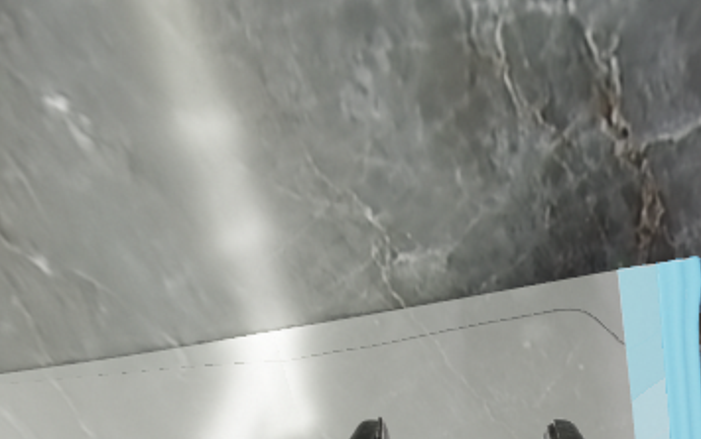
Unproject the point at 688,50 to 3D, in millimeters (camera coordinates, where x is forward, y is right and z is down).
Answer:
(85, 70, -35)

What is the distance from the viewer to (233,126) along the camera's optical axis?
0.379 ft

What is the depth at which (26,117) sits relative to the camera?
0.128 meters

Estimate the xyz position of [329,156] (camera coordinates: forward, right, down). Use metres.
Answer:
(0.111, -0.003, -0.014)

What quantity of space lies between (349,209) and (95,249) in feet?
0.226

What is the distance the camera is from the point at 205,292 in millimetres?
129

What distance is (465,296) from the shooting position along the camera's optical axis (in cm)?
11.1

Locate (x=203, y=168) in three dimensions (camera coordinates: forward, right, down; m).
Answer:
(0.120, -0.033, -0.012)

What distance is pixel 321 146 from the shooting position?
0.364 feet

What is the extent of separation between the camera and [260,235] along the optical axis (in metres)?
0.121

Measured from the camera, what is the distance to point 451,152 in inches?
4.07

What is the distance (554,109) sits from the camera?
0.312 ft

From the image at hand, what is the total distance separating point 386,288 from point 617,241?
57 mm

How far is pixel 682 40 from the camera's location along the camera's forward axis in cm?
8.5
